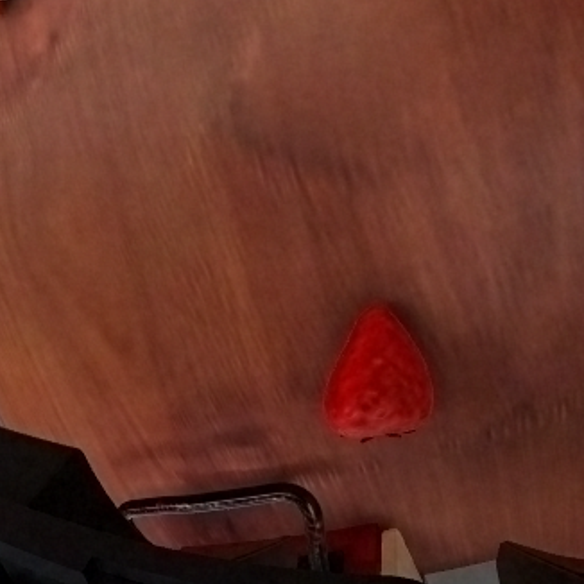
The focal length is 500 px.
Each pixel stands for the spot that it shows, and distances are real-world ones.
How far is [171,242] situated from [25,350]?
111 millimetres

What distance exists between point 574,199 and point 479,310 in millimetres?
57

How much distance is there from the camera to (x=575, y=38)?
5.52 inches

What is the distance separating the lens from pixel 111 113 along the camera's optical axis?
0.186 metres

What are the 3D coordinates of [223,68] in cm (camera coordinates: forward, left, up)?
(17.1, 2.9, 8.1)

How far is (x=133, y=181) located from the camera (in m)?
0.193

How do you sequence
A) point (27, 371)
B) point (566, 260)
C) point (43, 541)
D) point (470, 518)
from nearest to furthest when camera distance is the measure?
point (43, 541) → point (566, 260) → point (470, 518) → point (27, 371)

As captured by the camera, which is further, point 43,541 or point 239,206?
point 239,206

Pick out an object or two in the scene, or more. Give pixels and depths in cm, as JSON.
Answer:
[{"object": "red strawberry", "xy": [386, 369], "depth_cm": 16.4}]

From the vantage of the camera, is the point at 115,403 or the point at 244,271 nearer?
the point at 244,271

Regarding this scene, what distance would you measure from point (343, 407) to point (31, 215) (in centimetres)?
16.3

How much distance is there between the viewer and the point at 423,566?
239mm

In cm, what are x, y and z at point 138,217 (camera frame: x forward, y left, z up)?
(19.8, 6.4, 2.9)

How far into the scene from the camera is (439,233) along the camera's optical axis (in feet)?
0.577

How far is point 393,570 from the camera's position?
19.7 centimetres

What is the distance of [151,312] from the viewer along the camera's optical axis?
212 mm

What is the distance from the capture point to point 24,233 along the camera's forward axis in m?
0.213

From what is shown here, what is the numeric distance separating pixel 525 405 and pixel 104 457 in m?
0.215
